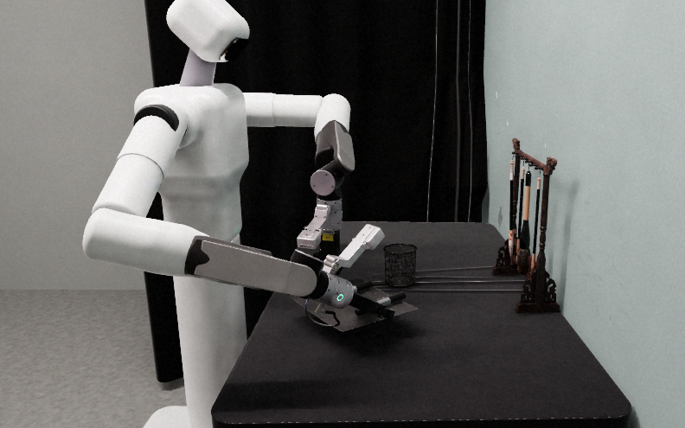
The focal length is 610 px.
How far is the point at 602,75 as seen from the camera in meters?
1.157

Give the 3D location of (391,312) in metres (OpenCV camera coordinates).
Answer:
(0.100, 0.202, 1.238)

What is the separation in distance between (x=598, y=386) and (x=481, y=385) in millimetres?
212

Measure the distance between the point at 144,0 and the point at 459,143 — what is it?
1296mm

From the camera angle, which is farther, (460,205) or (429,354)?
(460,205)

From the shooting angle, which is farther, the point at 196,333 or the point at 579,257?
the point at 196,333

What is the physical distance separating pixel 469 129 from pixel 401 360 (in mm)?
1285

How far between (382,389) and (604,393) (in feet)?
1.304

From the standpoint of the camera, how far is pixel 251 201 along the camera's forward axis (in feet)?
7.610

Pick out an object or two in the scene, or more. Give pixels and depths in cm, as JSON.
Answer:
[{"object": "dark brown brush rack", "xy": [540, 275], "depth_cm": 138.2}, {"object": "black mesh pen holder", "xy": [406, 283], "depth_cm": 160.3}]

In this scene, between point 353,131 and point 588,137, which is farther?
point 353,131

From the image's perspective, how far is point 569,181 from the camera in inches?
53.22

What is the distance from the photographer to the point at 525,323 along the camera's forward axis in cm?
135.5

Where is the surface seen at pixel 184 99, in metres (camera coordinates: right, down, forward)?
(-0.334, -0.242, 1.307)

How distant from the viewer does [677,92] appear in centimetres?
87.7

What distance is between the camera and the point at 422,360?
1209 millimetres

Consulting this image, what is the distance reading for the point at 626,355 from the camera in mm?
1061

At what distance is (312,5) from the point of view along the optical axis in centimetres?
228.3
